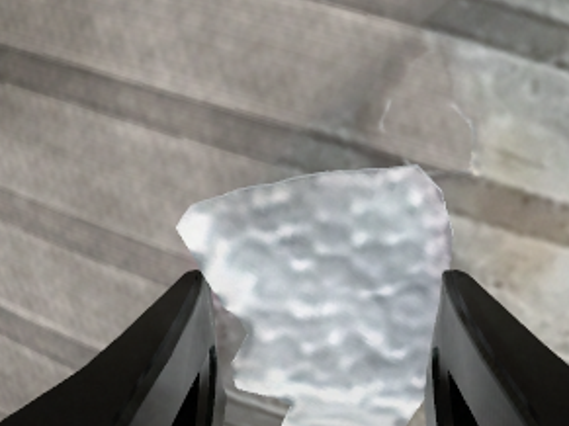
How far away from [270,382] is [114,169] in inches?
3.78

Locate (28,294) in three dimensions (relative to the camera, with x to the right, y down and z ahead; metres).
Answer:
(-0.085, 0.028, 0.195)

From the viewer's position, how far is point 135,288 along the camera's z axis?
0.184 meters

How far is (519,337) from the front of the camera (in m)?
0.072

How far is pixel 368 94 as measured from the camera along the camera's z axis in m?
0.153

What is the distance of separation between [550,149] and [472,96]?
2.5 cm

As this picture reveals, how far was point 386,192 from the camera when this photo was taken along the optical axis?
0.302 feet

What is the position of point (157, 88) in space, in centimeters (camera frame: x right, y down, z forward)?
(-3.5, -3.3, 16.4)

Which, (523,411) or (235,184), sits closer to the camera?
(523,411)

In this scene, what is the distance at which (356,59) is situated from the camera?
0.151 metres

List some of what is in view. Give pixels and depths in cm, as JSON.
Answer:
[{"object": "larger white scrap", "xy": [335, 348], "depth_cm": 9.8}]

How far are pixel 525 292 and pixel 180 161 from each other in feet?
0.329

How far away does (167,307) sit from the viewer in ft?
0.273

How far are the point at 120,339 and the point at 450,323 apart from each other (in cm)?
4.4

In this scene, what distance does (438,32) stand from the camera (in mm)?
145

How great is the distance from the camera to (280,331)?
0.097 m
